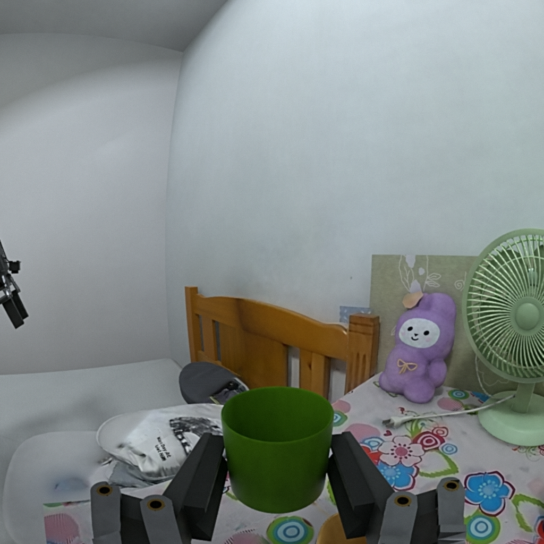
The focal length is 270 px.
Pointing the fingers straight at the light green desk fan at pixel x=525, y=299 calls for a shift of 12.4 inches right and 2.5 inches up.
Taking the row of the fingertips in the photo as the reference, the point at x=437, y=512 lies below it.
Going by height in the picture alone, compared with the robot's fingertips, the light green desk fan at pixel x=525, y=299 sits higher.
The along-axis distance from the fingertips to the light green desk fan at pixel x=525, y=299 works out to 4.4 inches.
